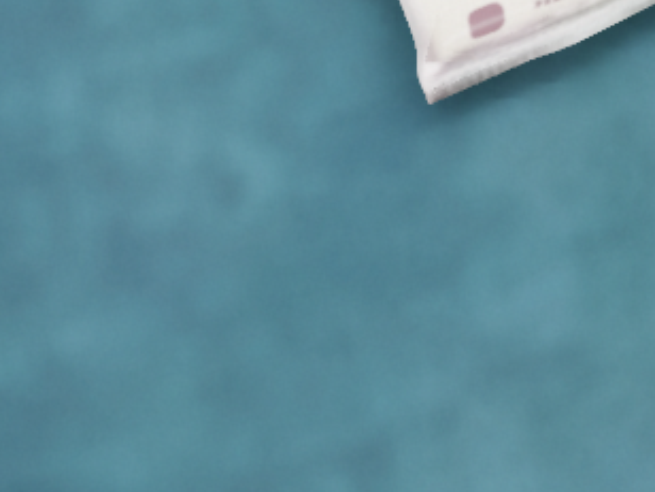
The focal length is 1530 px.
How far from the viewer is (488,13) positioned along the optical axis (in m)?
0.33

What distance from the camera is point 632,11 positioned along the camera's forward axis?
345 millimetres

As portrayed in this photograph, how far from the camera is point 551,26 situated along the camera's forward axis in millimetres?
336

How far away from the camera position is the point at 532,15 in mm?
331

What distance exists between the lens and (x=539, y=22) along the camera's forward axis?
33.3 cm

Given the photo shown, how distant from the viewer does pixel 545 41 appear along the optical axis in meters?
0.34

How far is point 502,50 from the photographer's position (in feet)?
1.11

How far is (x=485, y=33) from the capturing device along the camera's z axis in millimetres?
331

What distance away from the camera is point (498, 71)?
346 mm
